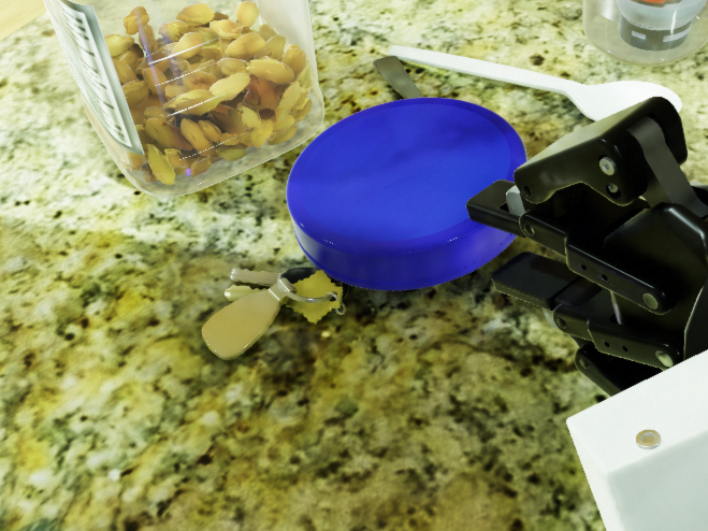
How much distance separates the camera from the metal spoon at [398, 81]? It's about 50.0 cm away.
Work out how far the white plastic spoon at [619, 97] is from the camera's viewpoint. The camera is 47.1 cm from the white plastic spoon at [619, 97].
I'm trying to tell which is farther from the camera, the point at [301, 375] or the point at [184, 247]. The point at [184, 247] is the more distant one.
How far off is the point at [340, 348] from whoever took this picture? The camera is 37.9 cm from the point at [340, 348].
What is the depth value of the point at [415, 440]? Depth: 34.5 cm.
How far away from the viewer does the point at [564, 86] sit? The depth is 47.2 cm.
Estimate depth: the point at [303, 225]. Close to 39.0 cm.
